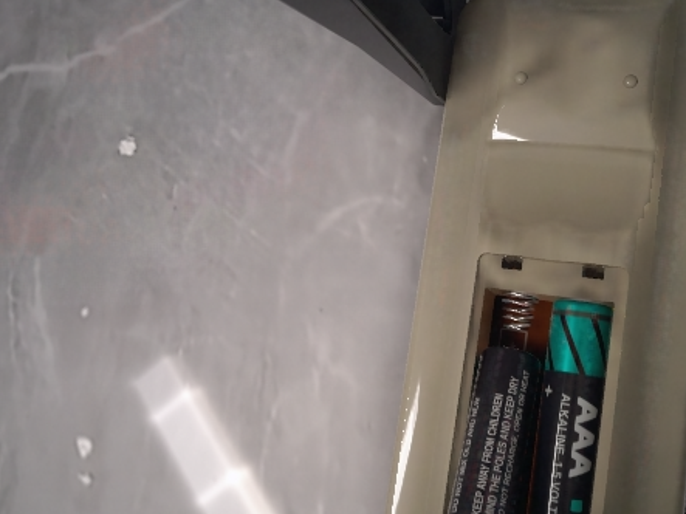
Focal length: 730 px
Prompt: How much farther from the camera is the spot at 79,215 than the spot at 615,268? (in centimetres) Round it. Answer in JSON.
Response: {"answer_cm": 7}

Prompt: How much farther from the camera is the spot at 288,494 than the spot at 542,242? (in centimetres) Round it. Answer in JSON.
Response: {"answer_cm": 3}

Prompt: How much farther from the camera is the spot at 96,233 than the spot at 426,510? (in centimetres) Round it. Answer in JSON.
Response: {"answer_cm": 6}

Prompt: Find the depth of the spot at 307,246. (in centimetres) Round it. Answer in JSON.
Response: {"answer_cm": 16}

